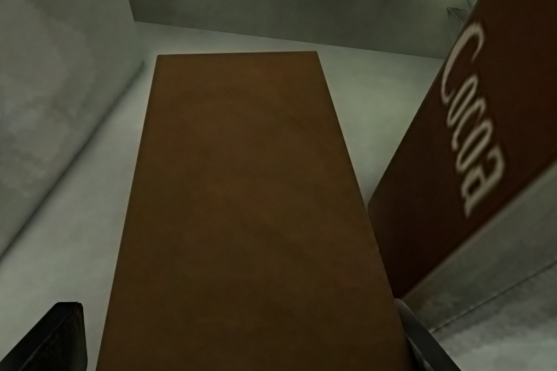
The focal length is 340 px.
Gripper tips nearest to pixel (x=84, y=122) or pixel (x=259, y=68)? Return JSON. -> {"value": "pixel (x=259, y=68)"}
